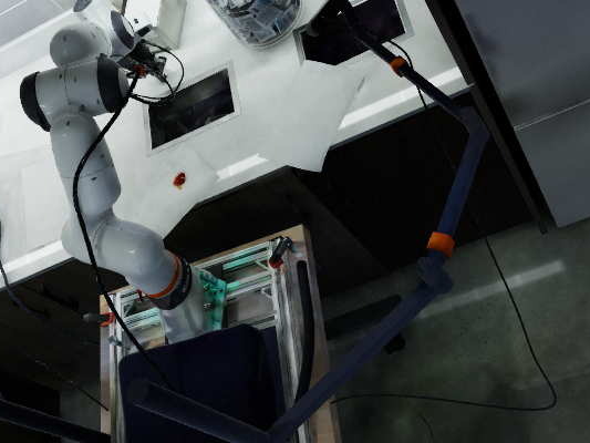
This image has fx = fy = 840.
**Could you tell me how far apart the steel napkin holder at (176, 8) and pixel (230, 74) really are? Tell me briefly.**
Close to 30 cm.

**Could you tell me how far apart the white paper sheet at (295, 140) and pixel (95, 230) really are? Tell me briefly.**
Close to 55 cm.

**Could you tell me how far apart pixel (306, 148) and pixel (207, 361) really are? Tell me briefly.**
Close to 56 cm.

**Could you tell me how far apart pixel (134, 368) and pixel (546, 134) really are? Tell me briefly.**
Close to 113 cm.

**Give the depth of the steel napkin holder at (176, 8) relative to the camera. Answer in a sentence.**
I'd estimate 236 cm.

